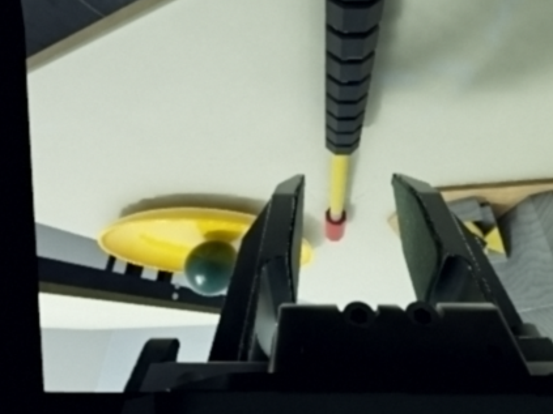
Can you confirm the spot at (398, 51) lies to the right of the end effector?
Yes
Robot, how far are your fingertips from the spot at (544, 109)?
~0.11 m
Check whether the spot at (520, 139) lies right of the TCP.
Yes
